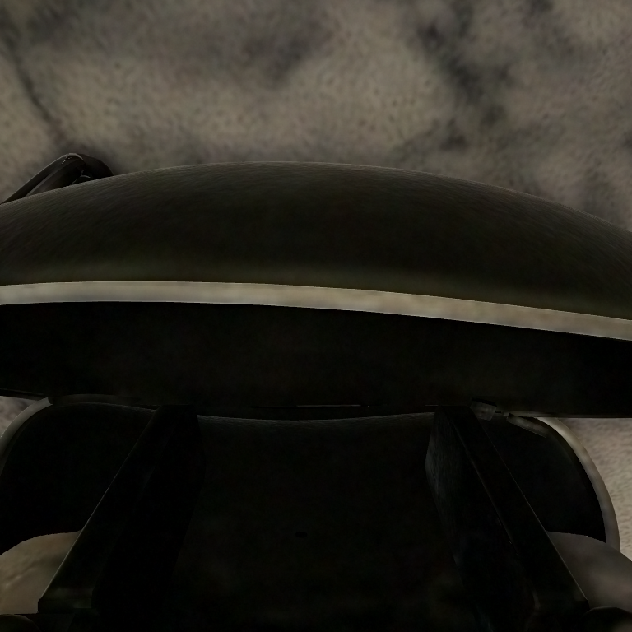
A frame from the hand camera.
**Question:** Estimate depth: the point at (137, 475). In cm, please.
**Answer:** I'd say 5.7 cm.

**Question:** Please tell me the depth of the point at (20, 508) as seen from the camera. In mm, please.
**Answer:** Close to 97 mm.

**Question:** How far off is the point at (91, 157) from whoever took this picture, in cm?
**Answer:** Around 7.8 cm.

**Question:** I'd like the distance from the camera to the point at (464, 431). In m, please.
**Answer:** It's roughly 0.067 m from the lens.

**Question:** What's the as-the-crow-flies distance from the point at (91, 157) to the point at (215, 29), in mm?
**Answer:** I'd say 38 mm.

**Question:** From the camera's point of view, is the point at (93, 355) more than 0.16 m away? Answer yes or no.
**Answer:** No.

